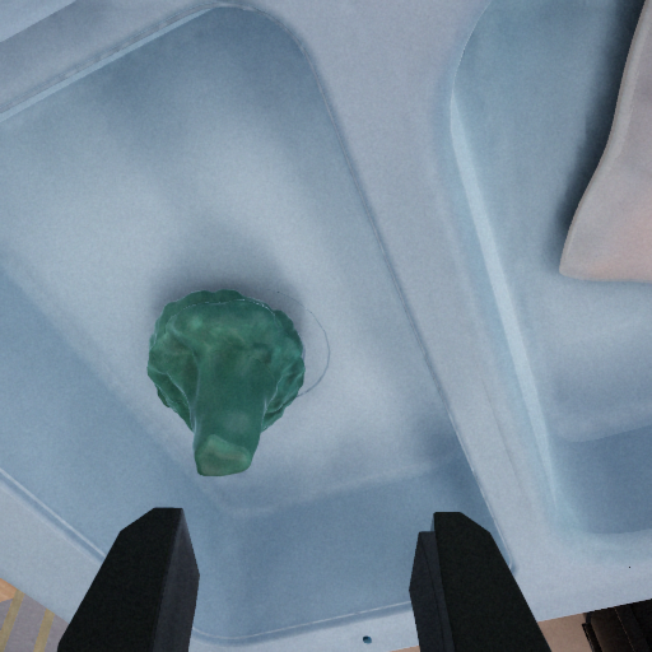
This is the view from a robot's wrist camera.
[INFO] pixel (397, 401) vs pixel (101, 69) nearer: pixel (101, 69)
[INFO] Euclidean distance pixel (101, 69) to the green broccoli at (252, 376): 0.086 metres
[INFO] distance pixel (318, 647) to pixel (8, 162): 0.190 metres
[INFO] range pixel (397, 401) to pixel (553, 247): 0.076 metres
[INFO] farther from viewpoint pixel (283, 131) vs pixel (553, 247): pixel (553, 247)
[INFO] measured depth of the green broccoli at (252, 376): 0.156 metres
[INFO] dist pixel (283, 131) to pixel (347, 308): 0.059 metres
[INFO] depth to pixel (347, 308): 0.178 metres
